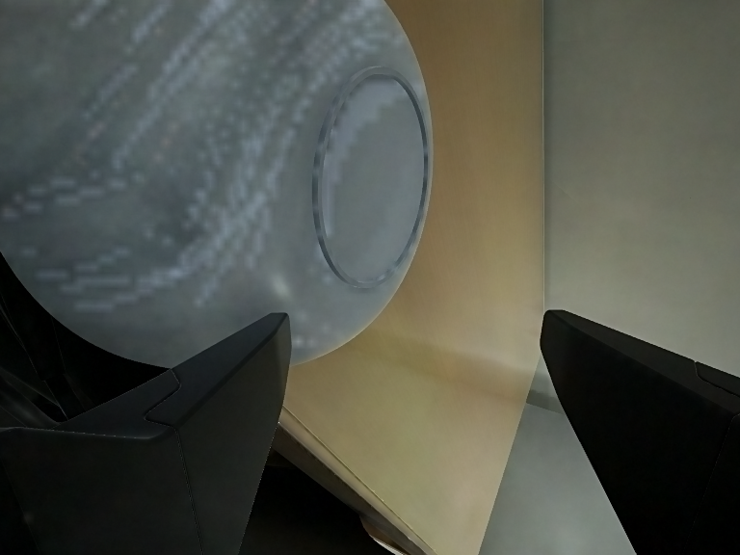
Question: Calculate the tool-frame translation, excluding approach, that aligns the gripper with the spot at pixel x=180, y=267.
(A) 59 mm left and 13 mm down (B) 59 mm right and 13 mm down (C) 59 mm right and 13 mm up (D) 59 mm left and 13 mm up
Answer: D

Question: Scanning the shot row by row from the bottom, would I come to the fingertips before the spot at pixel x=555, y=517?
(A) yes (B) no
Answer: B

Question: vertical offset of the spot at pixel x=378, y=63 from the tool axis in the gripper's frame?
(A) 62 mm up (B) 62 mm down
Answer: A

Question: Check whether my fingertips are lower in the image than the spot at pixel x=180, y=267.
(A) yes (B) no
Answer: A

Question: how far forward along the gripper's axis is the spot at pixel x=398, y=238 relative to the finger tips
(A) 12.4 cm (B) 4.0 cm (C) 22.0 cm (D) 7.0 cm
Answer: D

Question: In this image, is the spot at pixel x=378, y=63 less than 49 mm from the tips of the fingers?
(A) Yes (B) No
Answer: B

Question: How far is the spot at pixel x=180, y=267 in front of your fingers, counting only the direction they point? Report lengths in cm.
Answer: 1.2 cm

